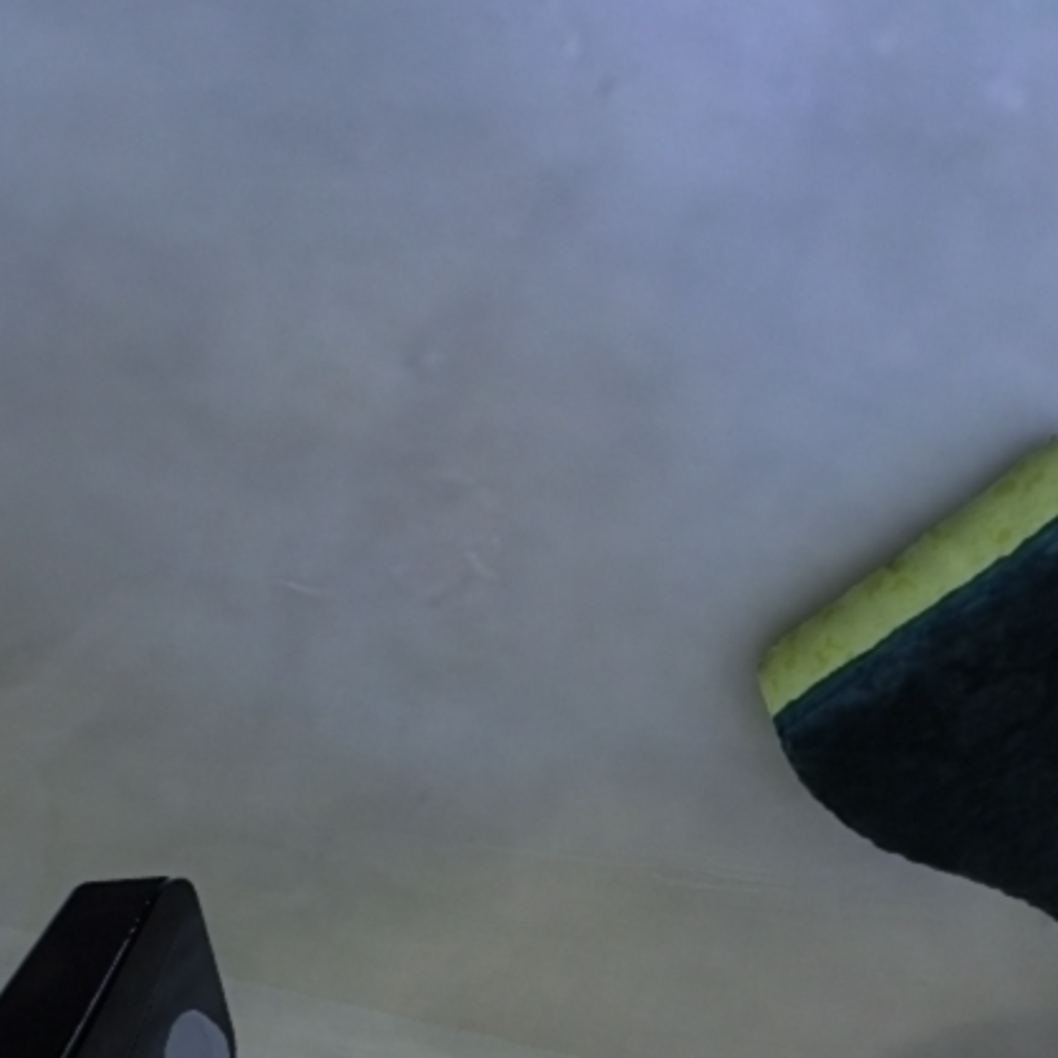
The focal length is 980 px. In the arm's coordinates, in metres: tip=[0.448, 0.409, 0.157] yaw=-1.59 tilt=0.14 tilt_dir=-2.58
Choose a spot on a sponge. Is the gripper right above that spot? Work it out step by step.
Sponge: at (1001, 645)
Where the gripper would land: (691, 399)
Gap right in the picture ~ 0.049 m
Gap up in the picture ~ -0.036 m
Picture right, in the arm's axes = (cos(yaw), sin(yaw)) = (cos(-1.59), sin(-1.59)) = (-0.019, -1.000)
Picture up, in the arm's axes = (-sin(yaw), cos(yaw)) = (1.000, -0.019)
Move = gap right * picture right + gap up * picture up = 0.049 * (-0.019, -1.000) + (-0.036) * (1.000, -0.019) = (-0.037, -0.048) m
Goal = tip + move = (0.448, 0.409) + (-0.037, -0.048) = (0.411, 0.361) m
Distance to move = sqrt((-0.037)**2 + (-0.048)**2) = 0.061 m
Lined up (within 0.02 m)? 0.061 >= 0.02, so no
